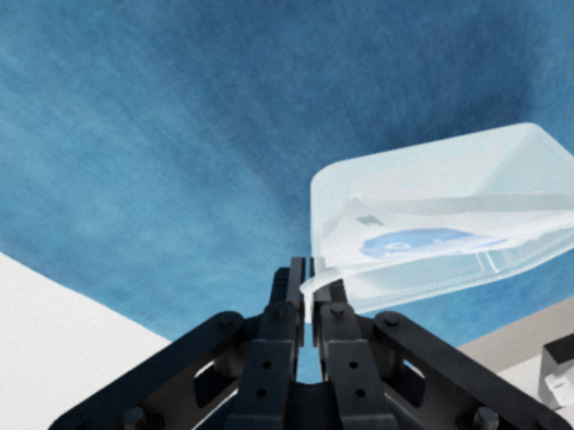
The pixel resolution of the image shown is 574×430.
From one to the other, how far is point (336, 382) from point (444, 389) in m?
0.033

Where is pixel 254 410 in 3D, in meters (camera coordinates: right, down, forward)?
(-0.007, 0.046, 0.082)

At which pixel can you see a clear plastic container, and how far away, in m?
(495, 202), 0.136 m

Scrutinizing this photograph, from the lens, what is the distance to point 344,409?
0.267 feet

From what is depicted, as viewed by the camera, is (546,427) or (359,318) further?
(359,318)

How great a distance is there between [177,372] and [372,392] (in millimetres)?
54

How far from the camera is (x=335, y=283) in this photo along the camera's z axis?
0.149 m

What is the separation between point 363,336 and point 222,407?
51 mm

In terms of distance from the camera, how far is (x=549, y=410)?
8.4cm

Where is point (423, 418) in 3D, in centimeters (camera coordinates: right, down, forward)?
(4.2, 6.4, 10.6)

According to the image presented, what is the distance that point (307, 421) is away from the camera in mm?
86

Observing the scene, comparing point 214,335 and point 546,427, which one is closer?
point 546,427

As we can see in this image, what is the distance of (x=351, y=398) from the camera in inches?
3.31

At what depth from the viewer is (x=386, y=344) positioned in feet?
0.371

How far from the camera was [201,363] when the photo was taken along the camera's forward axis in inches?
4.20

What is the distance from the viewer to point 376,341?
11.6cm

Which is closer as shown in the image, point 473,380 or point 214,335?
point 473,380
